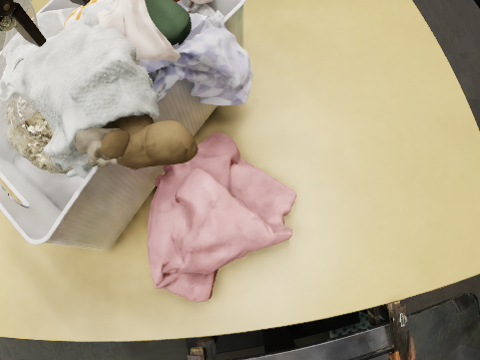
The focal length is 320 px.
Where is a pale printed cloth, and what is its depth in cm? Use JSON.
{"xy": [137, 28], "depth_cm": 28.1}
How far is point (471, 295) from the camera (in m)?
0.36
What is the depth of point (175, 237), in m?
0.36
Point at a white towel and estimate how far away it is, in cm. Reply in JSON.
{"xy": [75, 62], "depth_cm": 27.1}
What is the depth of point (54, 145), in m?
0.26
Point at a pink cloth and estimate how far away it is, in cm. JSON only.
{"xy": [190, 228], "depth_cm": 35.5}
